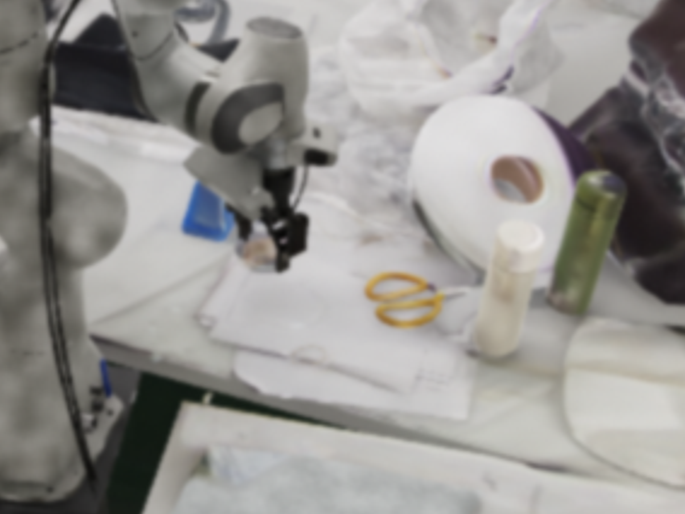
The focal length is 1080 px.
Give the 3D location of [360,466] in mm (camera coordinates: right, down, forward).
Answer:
(21, 252, 1289)

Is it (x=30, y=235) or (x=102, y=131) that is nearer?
(x=30, y=235)

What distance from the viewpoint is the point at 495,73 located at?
5.540 feet

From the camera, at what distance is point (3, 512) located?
4.321ft

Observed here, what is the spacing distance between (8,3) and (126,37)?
304mm

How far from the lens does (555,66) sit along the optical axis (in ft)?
6.083

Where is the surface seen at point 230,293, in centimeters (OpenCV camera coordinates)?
(-16.0, 5.2, 152.1)

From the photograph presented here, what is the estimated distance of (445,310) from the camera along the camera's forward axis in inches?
59.40

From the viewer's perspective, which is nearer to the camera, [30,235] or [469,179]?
[30,235]

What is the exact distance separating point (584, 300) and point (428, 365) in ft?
0.849

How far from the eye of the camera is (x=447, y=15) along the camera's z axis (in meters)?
1.880

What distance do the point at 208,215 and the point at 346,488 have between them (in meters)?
0.523

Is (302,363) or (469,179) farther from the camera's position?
(469,179)

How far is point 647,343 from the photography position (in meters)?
1.511

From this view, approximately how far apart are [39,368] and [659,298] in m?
0.891

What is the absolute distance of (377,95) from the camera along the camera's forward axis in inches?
66.04

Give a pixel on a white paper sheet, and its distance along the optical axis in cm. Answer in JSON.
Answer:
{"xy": [312, 305], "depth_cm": 151.5}

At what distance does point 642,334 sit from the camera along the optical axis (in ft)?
5.004
